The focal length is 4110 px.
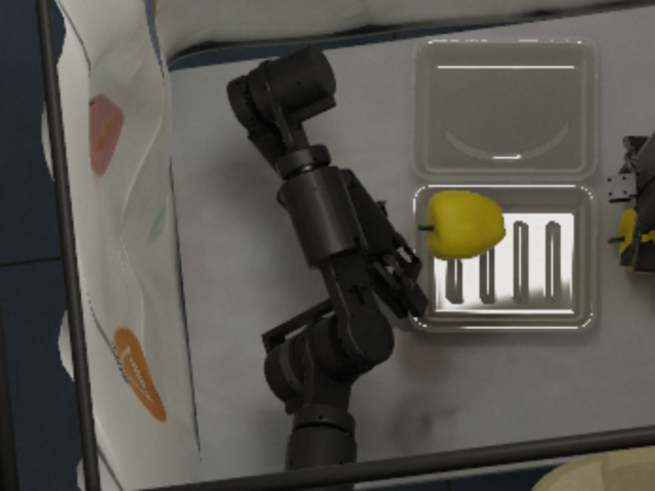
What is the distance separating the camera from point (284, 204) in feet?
14.46

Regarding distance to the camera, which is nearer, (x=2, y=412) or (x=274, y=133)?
(x=2, y=412)

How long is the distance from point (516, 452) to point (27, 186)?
200.3 cm

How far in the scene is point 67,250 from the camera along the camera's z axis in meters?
3.58

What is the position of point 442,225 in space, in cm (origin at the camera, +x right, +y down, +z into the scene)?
(12.6, -2.2, 450.7)

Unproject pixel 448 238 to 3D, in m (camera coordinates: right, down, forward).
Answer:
(0.132, -0.007, 4.506)

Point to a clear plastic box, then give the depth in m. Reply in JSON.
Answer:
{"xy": [506, 138], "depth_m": 4.587}

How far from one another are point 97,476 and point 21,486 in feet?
5.90

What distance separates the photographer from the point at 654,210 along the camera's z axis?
14.169ft

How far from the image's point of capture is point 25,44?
17.854ft

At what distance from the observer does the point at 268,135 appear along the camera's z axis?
4.32 m

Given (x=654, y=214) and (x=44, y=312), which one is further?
(x=44, y=312)

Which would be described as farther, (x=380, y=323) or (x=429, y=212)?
(x=429, y=212)

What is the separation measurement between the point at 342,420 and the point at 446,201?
0.39 meters

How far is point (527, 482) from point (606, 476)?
4.804 feet

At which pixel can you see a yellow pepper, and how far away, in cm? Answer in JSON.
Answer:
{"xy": [448, 212], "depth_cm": 450.7}

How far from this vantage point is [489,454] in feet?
11.47

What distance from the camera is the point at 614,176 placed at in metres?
4.37

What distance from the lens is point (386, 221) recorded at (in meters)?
4.42
